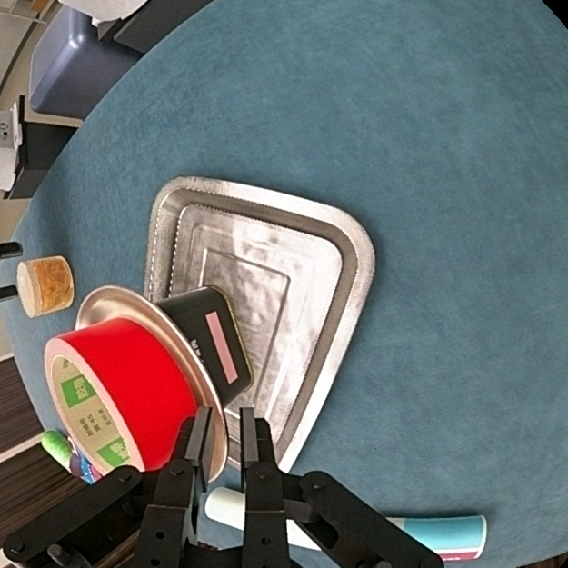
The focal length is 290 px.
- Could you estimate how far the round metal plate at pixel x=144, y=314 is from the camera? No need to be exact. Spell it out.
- fifteen centimetres
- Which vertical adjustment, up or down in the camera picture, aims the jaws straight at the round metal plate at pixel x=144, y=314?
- up
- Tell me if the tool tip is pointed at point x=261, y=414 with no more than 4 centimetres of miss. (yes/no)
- no
